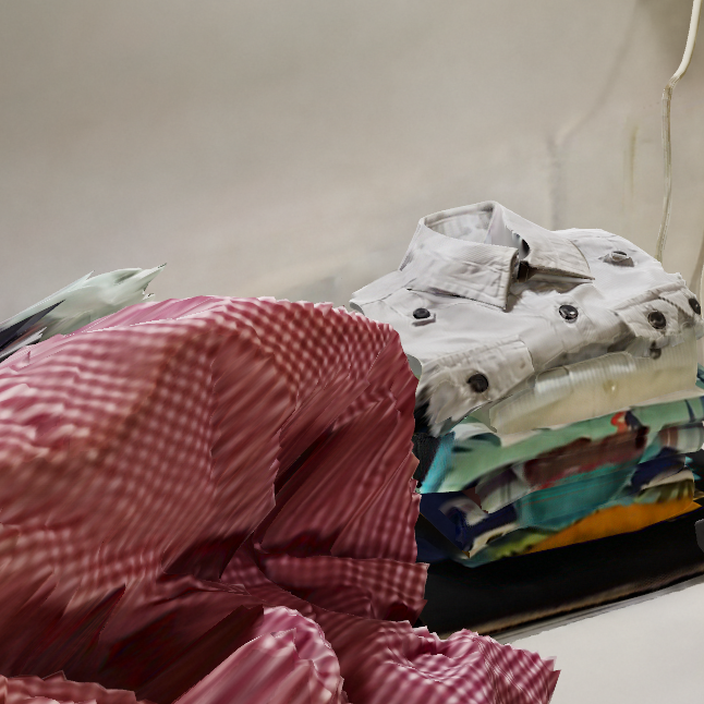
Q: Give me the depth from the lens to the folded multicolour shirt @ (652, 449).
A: About 81.8 cm.
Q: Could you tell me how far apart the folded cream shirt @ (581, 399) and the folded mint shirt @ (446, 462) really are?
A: About 10.0 cm.
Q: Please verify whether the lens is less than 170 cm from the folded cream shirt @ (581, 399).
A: Yep.
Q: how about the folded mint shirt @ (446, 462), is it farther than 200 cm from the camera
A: Nope.
